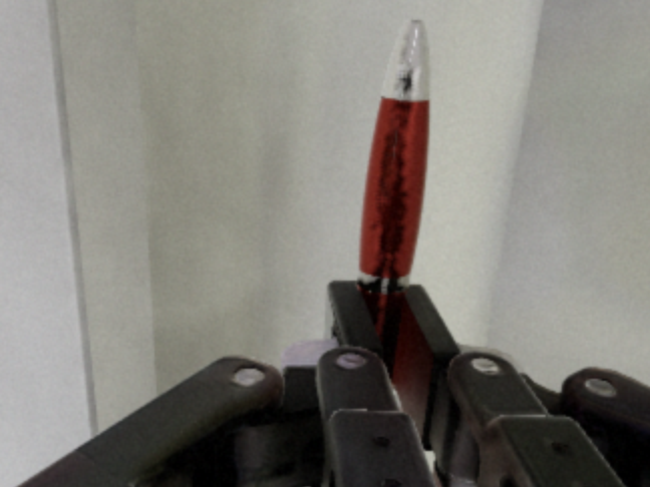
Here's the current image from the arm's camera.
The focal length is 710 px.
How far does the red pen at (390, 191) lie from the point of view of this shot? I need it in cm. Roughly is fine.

15 centimetres.

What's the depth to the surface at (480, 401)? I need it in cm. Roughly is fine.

The depth is 12 centimetres.

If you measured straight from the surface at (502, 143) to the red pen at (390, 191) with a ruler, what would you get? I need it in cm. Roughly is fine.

It's about 23 centimetres.

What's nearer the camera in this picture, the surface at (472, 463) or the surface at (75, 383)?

the surface at (472, 463)

